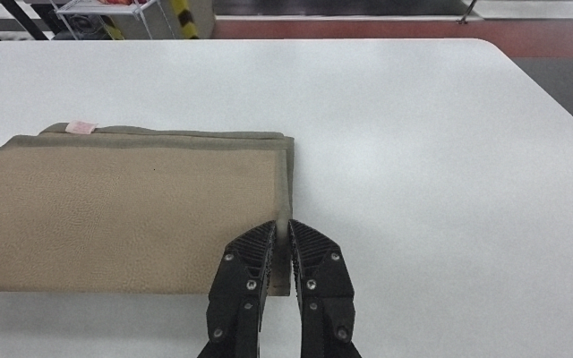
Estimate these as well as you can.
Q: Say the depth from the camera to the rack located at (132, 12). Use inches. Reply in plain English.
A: In this image, the depth of the rack located at (132, 12) is roughly 53 inches.
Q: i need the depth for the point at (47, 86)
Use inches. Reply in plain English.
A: Looking through the camera, the point at (47, 86) is about 14 inches away.
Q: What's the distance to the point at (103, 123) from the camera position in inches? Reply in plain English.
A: Measured from the camera, the point at (103, 123) is 13 inches away.
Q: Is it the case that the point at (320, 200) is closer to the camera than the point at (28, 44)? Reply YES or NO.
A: YES
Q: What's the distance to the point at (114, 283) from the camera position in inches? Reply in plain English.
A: The estimated depth of the point at (114, 283) from the camera is 6 inches.
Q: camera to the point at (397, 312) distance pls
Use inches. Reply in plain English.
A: The camera sees the point at (397, 312) at a depth of 7 inches.
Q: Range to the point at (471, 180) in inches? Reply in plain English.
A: From where the picture was taken, the point at (471, 180) is about 10 inches away.
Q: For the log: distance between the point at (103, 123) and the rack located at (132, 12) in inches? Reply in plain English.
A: The vector from the point at (103, 123) to the rack located at (132, 12) has a length of 63 inches.
